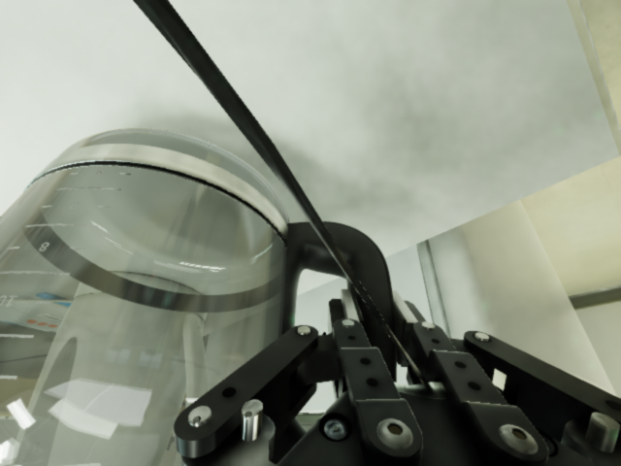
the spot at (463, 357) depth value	9 centimetres
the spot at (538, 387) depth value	9 centimetres
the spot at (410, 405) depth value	8 centimetres
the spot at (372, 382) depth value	8 centimetres
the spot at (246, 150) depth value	19 centimetres
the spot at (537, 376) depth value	9 centimetres
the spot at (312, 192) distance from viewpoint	22 centimetres
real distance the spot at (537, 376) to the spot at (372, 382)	6 centimetres
